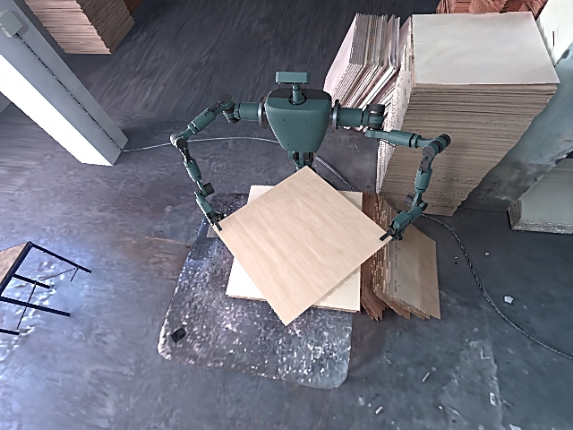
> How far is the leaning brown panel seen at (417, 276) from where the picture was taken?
Approx. 6.7 ft
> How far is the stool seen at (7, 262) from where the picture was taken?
Approx. 6.3 ft
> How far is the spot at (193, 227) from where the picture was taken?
Approx. 8.7 ft
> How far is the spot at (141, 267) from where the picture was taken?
Approx. 8.3 ft
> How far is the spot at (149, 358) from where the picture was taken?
Approx. 7.1 ft
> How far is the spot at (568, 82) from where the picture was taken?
Approx. 4.6 ft
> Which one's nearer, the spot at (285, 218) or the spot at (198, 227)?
The spot at (285, 218)
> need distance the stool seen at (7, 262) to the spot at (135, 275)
Approx. 2.7 ft
